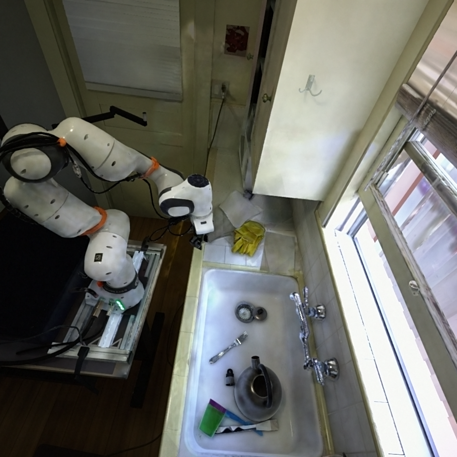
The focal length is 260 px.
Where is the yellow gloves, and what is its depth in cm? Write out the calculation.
Location: (246, 244)
Edges: (234, 234), (260, 240)
Apparent size = √((260 − 234)² + (240 − 234)²) = 27 px
True size ≈ 14.7 cm
Distance = focal length × true size / apparent size = 260 × 14.7 / 27 = 141.6 cm
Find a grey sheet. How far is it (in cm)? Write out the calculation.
Location: (284, 245)
Edges: (263, 251), (294, 256)
Apparent size = √((294 − 263)² + (256 − 251)²) = 31 px
True size ≈ 16.5 cm
Distance = focal length × true size / apparent size = 260 × 16.5 / 31 = 138.4 cm
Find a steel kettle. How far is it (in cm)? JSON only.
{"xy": [257, 388], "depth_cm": 109.8}
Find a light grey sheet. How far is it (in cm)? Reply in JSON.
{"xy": [238, 209], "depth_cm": 153.1}
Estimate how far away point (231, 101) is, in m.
1.739
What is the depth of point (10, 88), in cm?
174.3
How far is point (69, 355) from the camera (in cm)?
91.3
